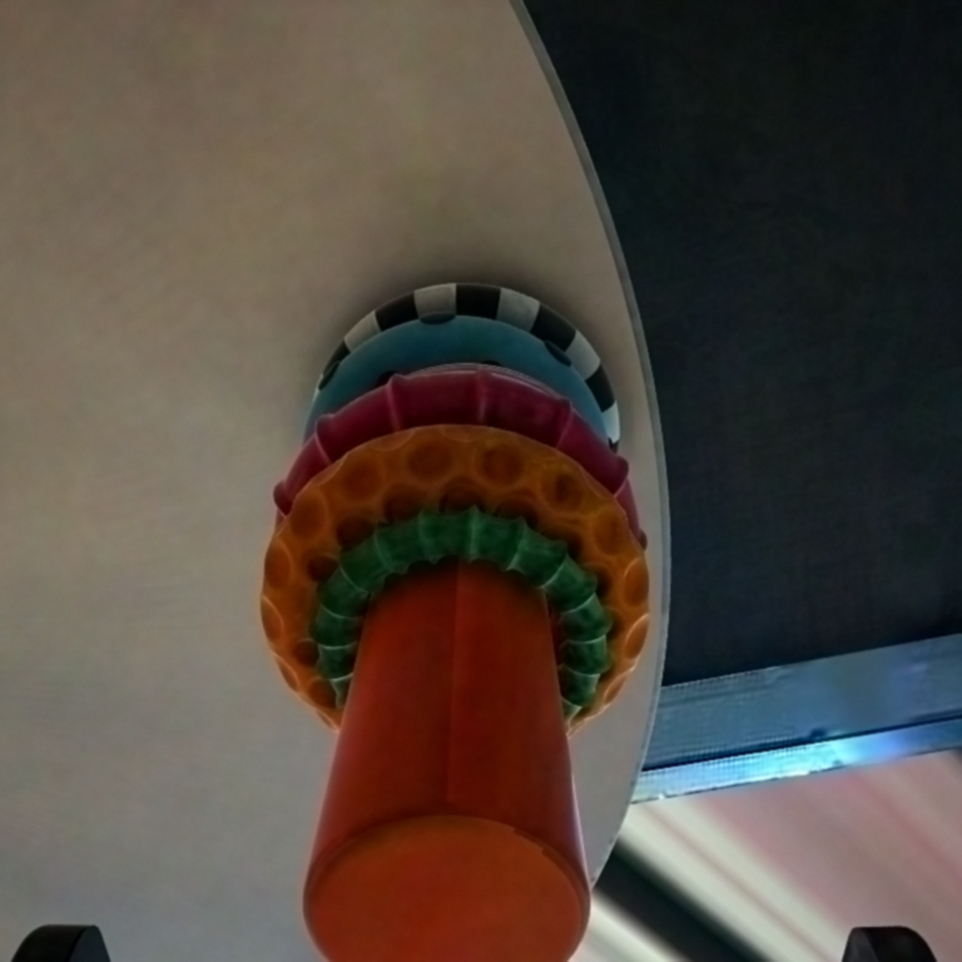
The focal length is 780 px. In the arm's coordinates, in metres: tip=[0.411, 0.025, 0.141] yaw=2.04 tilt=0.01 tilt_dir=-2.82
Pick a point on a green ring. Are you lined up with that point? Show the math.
Green ring: at (590, 634)
Spot straight below the gripper: (477, 427)
Offset right in the picture ~ 0.023 m
Offset up in the picture ~ -0.003 m
Picture right, in the arm's axes = (cos(yaw), sin(yaw)) = (cos(2.04), sin(2.04)) = (-0.452, 0.892)
Picture up, in the arm's axes = (-sin(yaw), cos(yaw)) = (-0.892, -0.452)
Move = offset right * picture right + offset up * picture up = 0.023 * (-0.452, 0.892) + (-0.003) * (-0.892, -0.452) = (-0.008, 0.022) m
Target = tip + move = (0.411, 0.025) + (-0.008, 0.022) = (0.403, 0.047) m
Distance to move = sqrt((-0.008)**2 + 0.022**2) = 0.023 m
Lined up (within 0.02 m)? 0.023 >= 0.02, so no
